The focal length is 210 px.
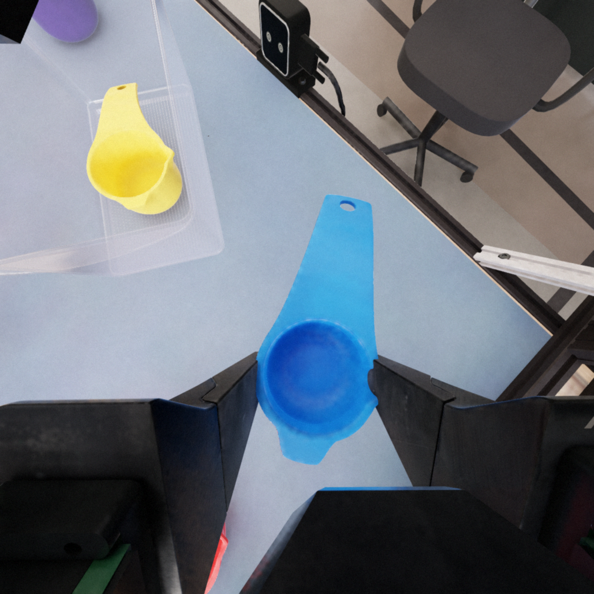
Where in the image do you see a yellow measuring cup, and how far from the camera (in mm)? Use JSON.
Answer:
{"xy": [126, 146], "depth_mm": 208}

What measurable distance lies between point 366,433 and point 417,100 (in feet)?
5.670

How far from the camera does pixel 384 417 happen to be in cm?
8.5

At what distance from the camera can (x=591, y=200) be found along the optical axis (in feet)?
3.795

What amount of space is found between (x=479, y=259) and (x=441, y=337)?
9.3cm

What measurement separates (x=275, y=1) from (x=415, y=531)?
35.2 centimetres

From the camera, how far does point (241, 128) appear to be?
0.807 ft

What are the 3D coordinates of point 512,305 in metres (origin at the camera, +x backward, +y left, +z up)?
(-0.224, -0.226, -0.009)

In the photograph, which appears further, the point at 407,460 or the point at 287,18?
the point at 287,18

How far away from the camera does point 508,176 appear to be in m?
1.170

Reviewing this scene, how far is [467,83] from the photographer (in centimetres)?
68.3

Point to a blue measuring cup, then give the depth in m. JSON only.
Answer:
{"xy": [305, 369], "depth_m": 0.115}

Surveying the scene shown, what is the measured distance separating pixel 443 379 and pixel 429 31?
3.664 feet

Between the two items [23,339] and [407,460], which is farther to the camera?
[23,339]

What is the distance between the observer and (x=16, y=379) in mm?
211

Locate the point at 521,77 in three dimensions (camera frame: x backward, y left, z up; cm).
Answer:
(-68.8, -72.5, 70.8)

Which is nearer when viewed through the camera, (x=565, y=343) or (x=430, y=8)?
(x=565, y=343)

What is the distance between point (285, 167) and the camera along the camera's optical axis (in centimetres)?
24.1

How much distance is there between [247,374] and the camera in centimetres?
7.9
